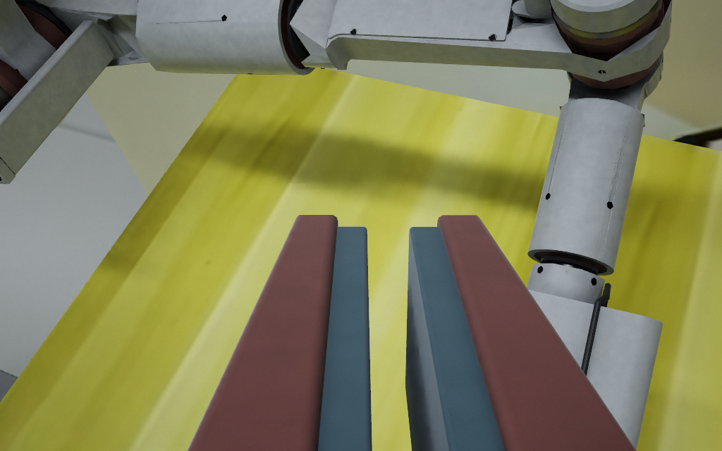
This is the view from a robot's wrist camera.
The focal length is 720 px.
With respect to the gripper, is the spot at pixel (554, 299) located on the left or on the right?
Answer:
Going by the photo, right.
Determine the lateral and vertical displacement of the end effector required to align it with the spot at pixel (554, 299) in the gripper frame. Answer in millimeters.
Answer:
Move the gripper 82 millimeters right and 106 millimeters down.
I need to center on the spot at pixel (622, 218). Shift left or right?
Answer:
Easy: right.
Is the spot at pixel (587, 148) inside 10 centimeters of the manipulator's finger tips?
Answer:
Nope.
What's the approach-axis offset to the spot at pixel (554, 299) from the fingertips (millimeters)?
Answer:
Approximately 220 millimeters.
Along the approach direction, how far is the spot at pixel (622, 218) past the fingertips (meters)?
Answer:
It's 0.249 meters.
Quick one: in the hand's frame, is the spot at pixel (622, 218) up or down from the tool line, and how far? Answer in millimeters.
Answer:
For the arm to point straight at the spot at pixel (622, 218), its up/down shift in the gripper's own frame is 79 millimeters down.
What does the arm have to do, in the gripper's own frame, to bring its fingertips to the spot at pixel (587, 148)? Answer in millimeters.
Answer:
The hand-frame displacement from the fingertips to the spot at pixel (587, 148) is 102 millimeters right, 48 millimeters down and 259 millimeters forward.
